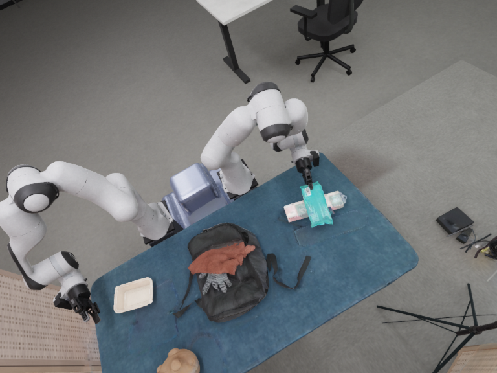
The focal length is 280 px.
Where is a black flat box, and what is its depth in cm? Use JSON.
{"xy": [459, 221], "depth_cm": 186.2}
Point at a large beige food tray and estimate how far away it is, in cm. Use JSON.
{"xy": [136, 298], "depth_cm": 132.0}
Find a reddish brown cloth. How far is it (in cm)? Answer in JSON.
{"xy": [222, 261], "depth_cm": 125.7}
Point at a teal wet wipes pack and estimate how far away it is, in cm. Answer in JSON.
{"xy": [321, 215], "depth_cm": 126.4}
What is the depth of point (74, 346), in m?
1.664
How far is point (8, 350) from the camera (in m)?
1.294
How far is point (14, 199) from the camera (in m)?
0.892
